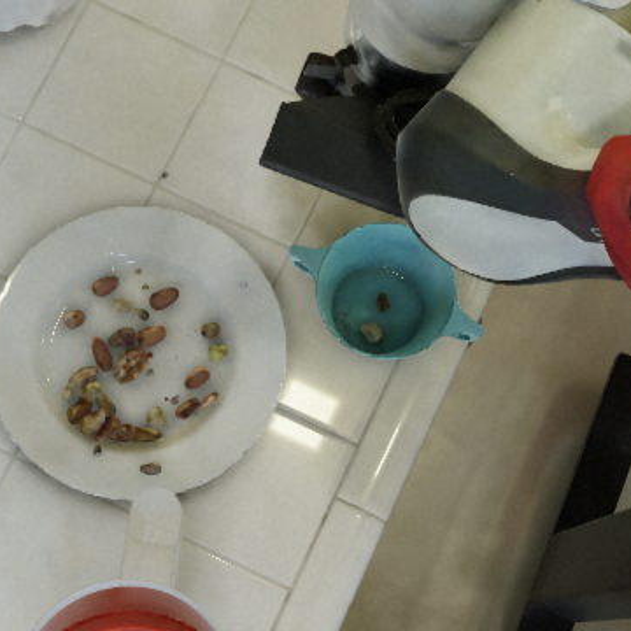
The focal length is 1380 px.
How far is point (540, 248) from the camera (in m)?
0.604
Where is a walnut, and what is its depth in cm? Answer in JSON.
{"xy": [121, 370], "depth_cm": 97.4}
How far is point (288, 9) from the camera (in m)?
1.065
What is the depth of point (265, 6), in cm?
106.5
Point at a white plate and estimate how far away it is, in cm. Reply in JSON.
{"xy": [195, 456], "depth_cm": 96.2}
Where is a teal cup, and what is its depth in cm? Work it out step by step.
Pixel: (340, 290)
Endpoints: (352, 229), (418, 353)
Apparent size = √((418 - 352)² + (353 - 229)²) = 140 px
True size ≈ 9.8 cm
Depth = focal length · true size / apparent size = 1380 · 9.8 / 140 = 96.6 cm
